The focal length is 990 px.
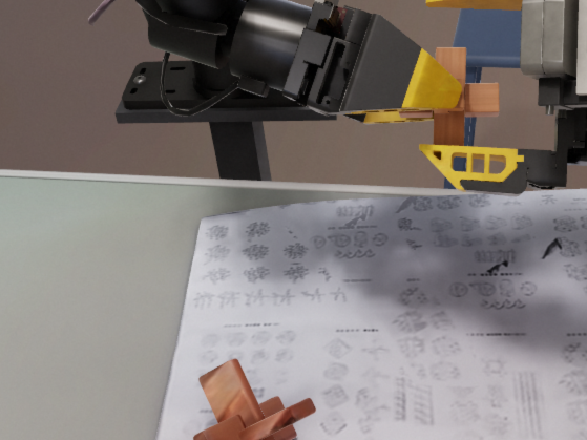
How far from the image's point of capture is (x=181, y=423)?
0.654 meters

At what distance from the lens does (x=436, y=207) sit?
0.789 m

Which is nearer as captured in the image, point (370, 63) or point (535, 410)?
point (370, 63)

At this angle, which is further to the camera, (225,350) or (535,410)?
(225,350)

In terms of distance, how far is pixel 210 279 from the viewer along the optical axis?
0.754 metres

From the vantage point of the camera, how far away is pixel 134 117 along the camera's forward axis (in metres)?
0.924

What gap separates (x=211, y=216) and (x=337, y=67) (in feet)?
0.857

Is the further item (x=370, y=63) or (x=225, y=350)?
(x=225, y=350)

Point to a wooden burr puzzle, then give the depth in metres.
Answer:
[251,434], 0.581 metres

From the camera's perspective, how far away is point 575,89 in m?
0.500

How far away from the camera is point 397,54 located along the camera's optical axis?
565 mm

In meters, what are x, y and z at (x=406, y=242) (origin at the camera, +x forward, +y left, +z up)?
(0.763, -0.087, -0.017)

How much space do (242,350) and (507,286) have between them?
195mm

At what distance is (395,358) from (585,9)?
281 mm

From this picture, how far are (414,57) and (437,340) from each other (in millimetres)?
215

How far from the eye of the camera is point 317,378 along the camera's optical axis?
0.671 m

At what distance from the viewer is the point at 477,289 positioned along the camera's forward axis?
718 mm

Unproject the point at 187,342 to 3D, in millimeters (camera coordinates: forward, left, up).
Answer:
(707, 75, -87)
